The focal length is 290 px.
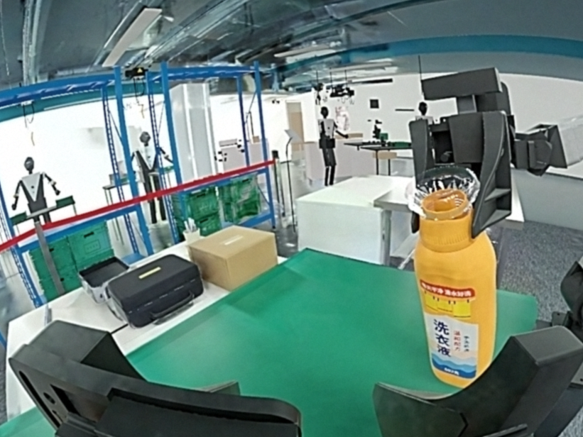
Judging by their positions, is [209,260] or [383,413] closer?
[383,413]

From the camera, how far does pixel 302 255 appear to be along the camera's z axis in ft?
3.29

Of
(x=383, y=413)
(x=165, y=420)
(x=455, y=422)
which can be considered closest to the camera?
(x=165, y=420)

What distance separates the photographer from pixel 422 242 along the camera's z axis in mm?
238

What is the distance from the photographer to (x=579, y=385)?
0.23m

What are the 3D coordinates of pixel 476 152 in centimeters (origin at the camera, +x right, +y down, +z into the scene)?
(18.1, -6.8, 24.3)

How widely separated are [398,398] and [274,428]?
0.09 meters

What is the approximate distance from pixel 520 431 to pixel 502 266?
153.0 cm

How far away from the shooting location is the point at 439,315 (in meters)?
0.26

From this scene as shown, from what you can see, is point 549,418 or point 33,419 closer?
point 549,418

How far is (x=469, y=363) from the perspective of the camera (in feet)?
0.86

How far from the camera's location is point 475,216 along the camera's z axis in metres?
0.20

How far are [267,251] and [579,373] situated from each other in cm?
87.3

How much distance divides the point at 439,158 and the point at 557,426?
55.5cm

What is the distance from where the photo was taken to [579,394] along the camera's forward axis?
0.800ft

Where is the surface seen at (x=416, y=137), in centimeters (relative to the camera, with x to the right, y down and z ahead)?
(12.7, -8.4, 27.3)

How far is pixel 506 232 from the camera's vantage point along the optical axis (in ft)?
3.67
